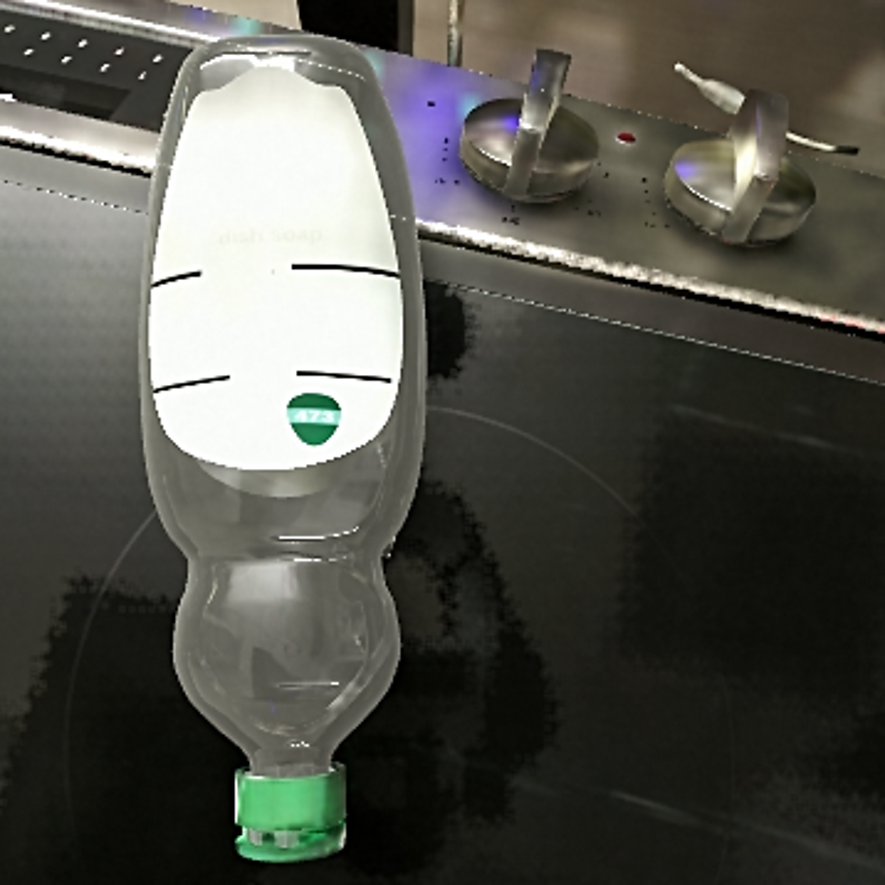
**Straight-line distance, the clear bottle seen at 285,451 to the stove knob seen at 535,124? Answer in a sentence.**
The clear bottle seen at 285,451 and the stove knob seen at 535,124 sit about 5.8 inches from each other.

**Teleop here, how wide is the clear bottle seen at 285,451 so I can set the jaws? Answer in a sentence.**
Side to side, the width of the clear bottle seen at 285,451 is about 3.2 inches.

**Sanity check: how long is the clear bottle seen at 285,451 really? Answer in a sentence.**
The object referred to as the clear bottle seen at 285,451 is roughly 8.4 inches long.

